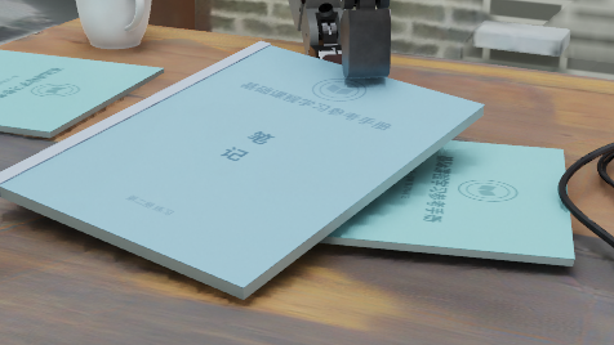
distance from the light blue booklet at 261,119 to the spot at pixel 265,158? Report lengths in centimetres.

6.2 cm

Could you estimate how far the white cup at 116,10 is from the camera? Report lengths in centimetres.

110.8 cm

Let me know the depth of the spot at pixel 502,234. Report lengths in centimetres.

70.0 cm

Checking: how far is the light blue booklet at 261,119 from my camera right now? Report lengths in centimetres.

80.3 cm

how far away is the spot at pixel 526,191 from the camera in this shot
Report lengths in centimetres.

77.3 cm

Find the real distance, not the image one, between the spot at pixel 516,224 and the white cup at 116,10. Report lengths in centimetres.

54.6 cm

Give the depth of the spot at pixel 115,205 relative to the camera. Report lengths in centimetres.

69.5 cm

